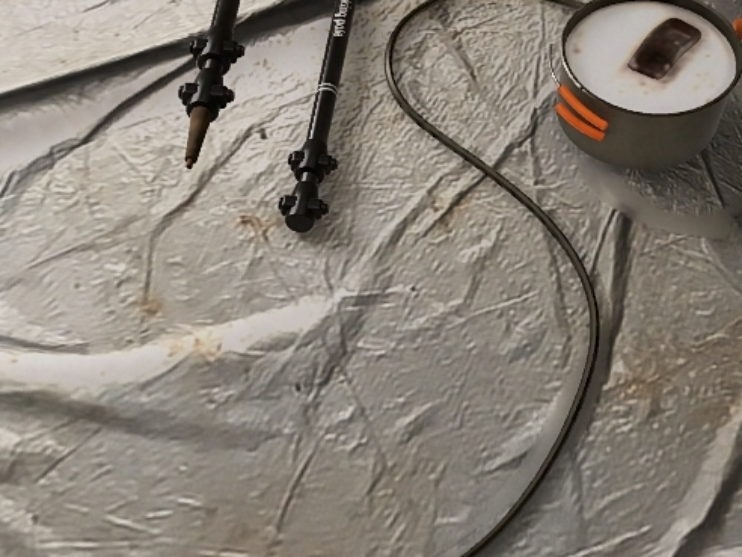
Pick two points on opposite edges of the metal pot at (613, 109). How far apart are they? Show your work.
Real size ~ 12.3 cm
Opposite edges: (556, 85), (735, 85)
Apparent size = 735 - 556 = 179 px
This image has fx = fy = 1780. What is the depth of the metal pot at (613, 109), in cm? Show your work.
Depth = focal length * real size / apparent size = 1780 * 12.3 / 179 = 122.3 cm
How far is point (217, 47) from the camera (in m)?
1.176
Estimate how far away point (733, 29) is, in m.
1.271
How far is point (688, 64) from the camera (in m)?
1.267
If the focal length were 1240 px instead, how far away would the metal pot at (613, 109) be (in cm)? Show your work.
Depth = focal length * real size / apparent size = 1240 * 12.3 / 179 = 85.2 cm
